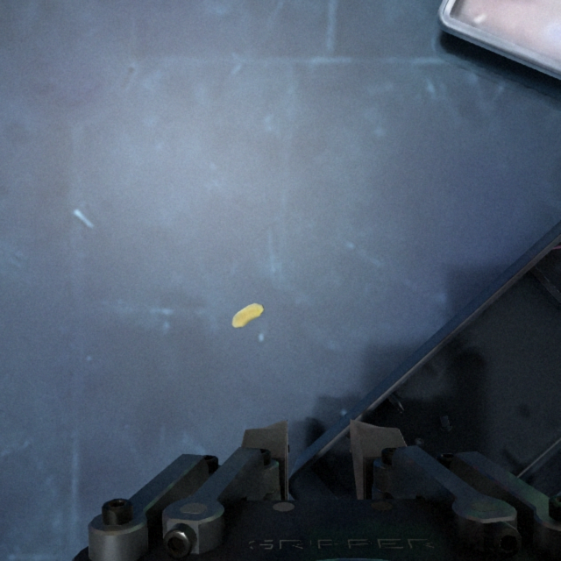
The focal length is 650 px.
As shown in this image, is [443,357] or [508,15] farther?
[443,357]

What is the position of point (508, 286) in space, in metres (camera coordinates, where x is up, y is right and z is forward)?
(-0.002, 0.087, 0.249)

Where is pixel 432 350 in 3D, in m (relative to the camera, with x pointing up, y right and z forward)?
(-0.027, 0.058, 0.251)

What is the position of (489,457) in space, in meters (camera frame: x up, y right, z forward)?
(-0.075, 0.089, 0.280)

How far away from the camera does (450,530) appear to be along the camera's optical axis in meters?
0.12

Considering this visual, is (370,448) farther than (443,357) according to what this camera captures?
No

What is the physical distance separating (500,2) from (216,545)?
9.13 inches

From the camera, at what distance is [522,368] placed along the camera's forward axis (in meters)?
0.28

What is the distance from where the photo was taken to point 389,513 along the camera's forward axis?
130 millimetres

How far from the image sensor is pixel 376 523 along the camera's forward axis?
12.5 centimetres

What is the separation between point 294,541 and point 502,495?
42 mm

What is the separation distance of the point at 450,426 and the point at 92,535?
197 millimetres

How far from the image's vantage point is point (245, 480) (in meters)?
0.14

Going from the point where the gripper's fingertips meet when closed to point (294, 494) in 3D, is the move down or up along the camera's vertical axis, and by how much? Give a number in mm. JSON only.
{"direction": "down", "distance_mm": 32}

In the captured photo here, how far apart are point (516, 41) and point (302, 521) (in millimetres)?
211

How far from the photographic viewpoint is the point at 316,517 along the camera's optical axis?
12.8 centimetres

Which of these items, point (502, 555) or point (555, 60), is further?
point (555, 60)

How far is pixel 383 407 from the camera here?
283 millimetres

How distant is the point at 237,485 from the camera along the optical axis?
0.14 metres

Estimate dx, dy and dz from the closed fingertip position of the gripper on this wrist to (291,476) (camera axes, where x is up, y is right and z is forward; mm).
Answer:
(-24, -8, 26)

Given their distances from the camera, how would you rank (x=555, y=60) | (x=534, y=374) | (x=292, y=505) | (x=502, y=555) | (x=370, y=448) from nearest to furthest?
(x=502, y=555) → (x=292, y=505) → (x=370, y=448) → (x=555, y=60) → (x=534, y=374)

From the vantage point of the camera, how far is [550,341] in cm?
27.8

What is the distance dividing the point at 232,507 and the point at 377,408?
16.0 centimetres

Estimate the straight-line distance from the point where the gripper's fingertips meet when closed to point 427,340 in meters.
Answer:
0.08

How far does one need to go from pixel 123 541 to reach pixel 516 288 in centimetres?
21.5

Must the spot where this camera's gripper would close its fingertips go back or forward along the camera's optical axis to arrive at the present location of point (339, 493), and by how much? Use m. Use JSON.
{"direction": "forward", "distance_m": 0.055}

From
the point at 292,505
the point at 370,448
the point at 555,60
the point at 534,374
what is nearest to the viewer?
the point at 292,505
